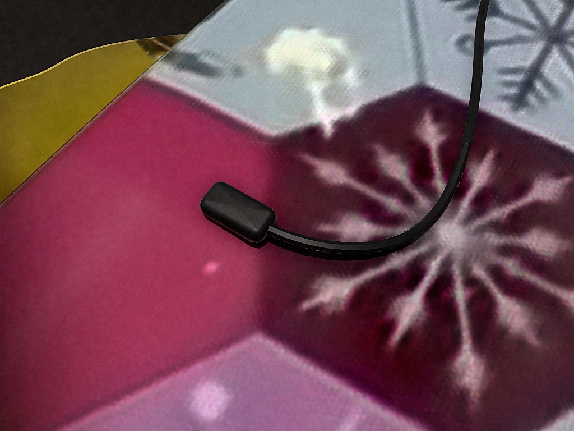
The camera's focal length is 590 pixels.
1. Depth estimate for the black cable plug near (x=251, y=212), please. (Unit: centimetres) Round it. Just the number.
15
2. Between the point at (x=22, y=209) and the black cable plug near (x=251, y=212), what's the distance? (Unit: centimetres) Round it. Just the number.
6
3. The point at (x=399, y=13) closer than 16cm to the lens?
No.
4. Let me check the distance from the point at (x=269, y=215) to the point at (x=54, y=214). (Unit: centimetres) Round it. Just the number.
6
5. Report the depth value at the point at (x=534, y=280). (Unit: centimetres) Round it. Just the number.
15
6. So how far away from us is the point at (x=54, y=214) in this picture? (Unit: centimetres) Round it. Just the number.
15
